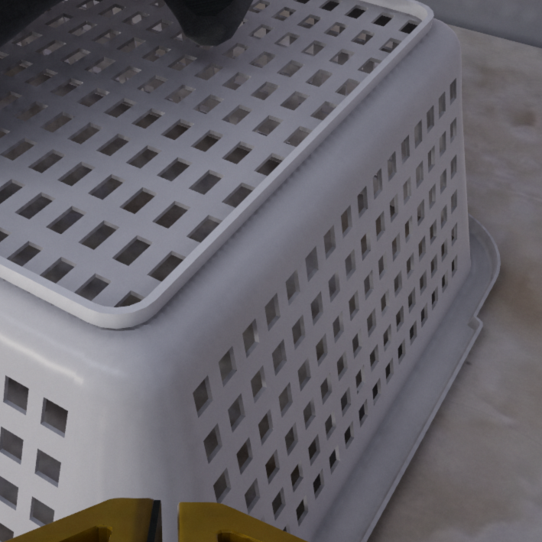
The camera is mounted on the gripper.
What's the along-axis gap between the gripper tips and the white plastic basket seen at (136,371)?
66 mm.

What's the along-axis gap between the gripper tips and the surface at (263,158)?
135 mm.

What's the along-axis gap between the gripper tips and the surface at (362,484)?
129 mm.

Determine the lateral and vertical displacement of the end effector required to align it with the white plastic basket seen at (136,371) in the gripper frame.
Left by 7 mm / down by 26 mm.

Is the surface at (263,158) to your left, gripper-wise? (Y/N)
N.

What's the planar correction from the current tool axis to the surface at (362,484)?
Right by 59 mm / down by 114 mm.

